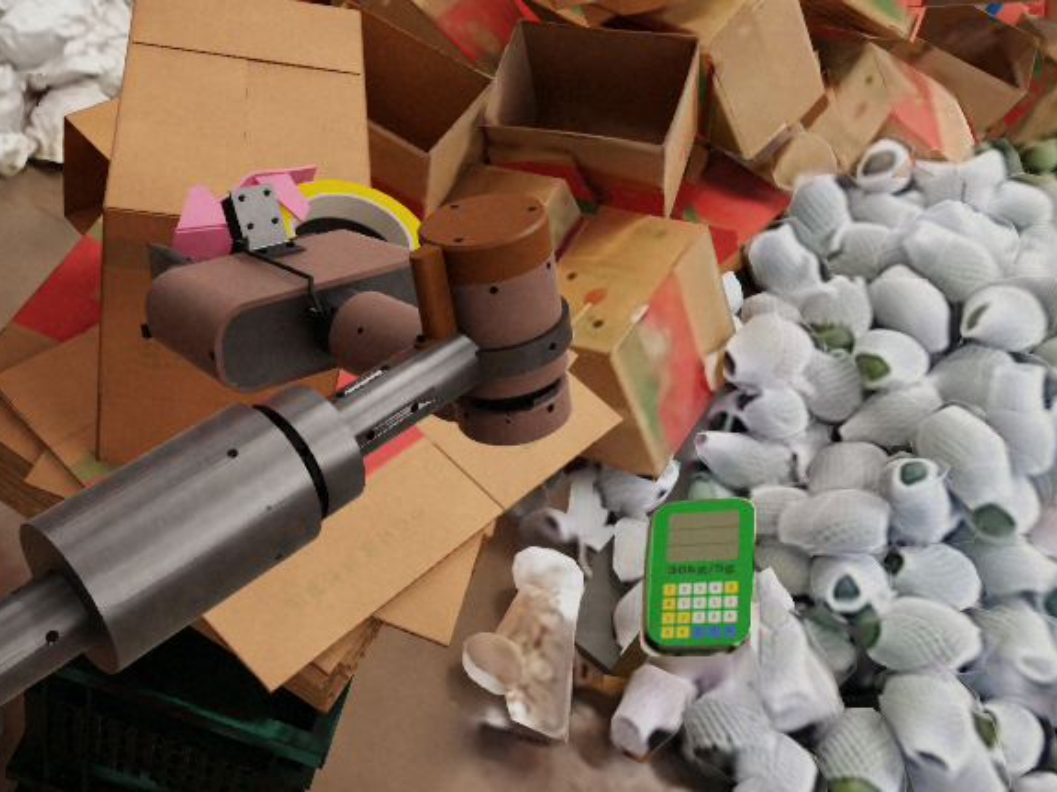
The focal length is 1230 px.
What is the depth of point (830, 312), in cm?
215.4
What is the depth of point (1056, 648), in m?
1.942
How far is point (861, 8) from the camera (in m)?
2.183
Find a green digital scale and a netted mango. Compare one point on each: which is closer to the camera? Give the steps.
Green digital scale: at (696, 604), depth ≈ 163.0 cm
Netted mango: at (604, 494), depth ≈ 209.5 cm
Depths: 163.0 < 209.5
Answer: green digital scale
